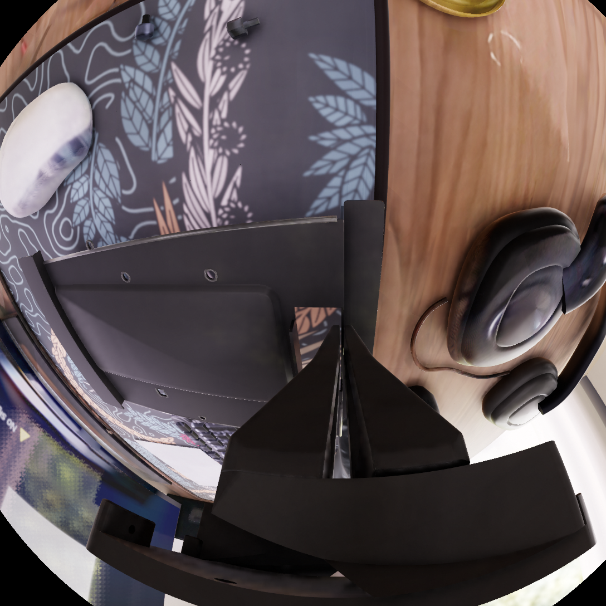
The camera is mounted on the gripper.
- the white mouse seen at column 67, row 143 z-depth: 9 centimeters
- the spot at pixel column 34, row 326 vs the spot at pixel column 232, row 418 nearer: the spot at pixel column 232, row 418
- camera-to-black drive bracket seen at column 228, row 366 distance: 12 centimeters
- the spot at pixel column 577, row 229 camera depth: 12 centimeters
- the spot at pixel column 397, row 202 camera distance: 13 centimeters
